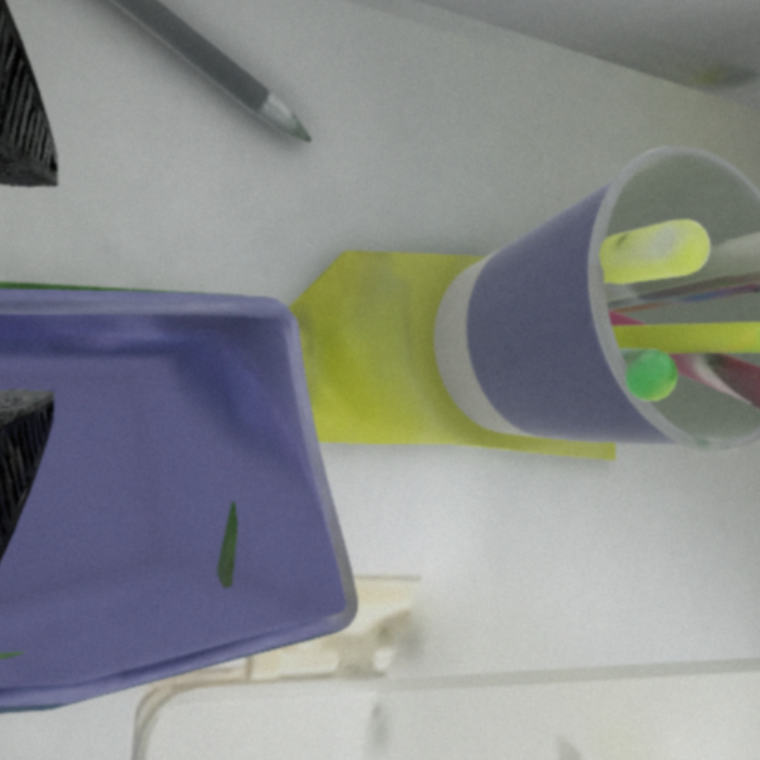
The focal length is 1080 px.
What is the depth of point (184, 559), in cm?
30.1
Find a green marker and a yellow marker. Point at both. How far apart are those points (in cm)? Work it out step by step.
Green marker: at (662, 377), depth: about 27.0 cm
Yellow marker: at (626, 260), depth: about 26.1 cm
Difference across the image: about 3.1 cm
Depth difference = 27.0 - 26.1 = 0.9 cm
Straight-line distance = sqrt(difference across the image^2 + depth difference^2) = sqrt(3.1^2 + 0.9^2) = 3.2 cm
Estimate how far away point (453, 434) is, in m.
0.37
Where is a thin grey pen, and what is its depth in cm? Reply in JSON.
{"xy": [246, 91], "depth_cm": 33.9}
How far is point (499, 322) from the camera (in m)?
0.32
